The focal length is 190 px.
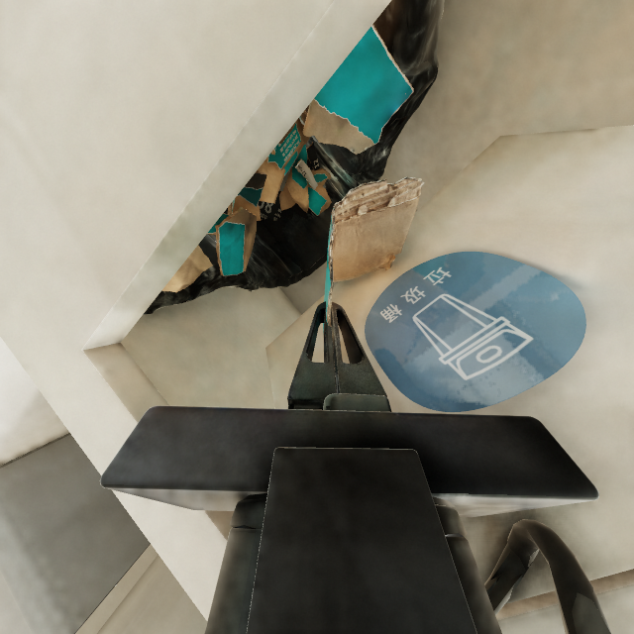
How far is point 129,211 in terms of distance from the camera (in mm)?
83

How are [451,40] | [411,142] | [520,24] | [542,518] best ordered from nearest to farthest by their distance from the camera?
1. [542,518]
2. [520,24]
3. [451,40]
4. [411,142]

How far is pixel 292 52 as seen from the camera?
62 mm

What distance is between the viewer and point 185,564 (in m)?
0.10

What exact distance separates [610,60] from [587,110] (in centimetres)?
2.6

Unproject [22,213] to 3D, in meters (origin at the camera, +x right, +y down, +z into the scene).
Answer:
(-0.154, -0.054, 0.098)

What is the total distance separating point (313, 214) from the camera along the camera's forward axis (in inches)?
17.84

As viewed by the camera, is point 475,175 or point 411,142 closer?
point 475,175

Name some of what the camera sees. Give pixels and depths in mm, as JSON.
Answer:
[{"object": "scrap", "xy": [243, 229], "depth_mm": 190}]

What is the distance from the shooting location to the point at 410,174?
34.2 cm

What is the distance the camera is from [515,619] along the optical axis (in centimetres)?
6.7

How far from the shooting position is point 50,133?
0.288ft

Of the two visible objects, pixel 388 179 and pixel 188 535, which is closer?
pixel 188 535

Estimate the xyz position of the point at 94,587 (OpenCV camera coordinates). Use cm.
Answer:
(-37.8, 46.0, 31.8)

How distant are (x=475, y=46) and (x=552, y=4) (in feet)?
0.18

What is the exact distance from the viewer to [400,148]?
1.032ft

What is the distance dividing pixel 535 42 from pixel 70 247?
0.33m

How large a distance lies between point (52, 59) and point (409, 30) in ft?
0.67
